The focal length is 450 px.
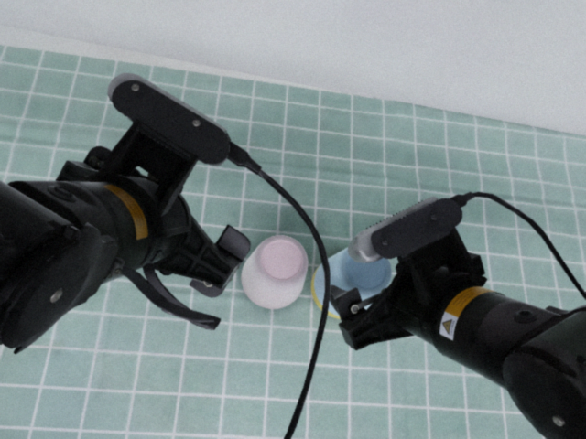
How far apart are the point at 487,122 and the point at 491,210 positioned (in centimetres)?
14.4

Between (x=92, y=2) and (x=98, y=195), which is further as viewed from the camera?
(x=92, y=2)

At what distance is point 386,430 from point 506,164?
40.7 cm

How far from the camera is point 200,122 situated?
0.28 m

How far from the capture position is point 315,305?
0.54 meters

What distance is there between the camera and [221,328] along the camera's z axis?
518mm

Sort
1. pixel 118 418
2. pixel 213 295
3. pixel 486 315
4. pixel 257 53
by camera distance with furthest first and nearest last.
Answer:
pixel 257 53 > pixel 118 418 > pixel 213 295 > pixel 486 315

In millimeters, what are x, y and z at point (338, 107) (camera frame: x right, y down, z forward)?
(65, -160, 649)

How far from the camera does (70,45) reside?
24.25 inches

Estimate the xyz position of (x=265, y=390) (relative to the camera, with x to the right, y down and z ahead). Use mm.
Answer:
(-31, 190, 504)

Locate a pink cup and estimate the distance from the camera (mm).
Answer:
(278, 287), 465 mm

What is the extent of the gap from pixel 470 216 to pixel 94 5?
0.55 meters

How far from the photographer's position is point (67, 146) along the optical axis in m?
0.56

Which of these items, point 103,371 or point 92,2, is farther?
point 92,2

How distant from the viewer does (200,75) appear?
0.63m

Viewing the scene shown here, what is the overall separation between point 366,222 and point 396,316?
22.8 centimetres

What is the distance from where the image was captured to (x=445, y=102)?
2.163 ft

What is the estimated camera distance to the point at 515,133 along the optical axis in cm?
67.8
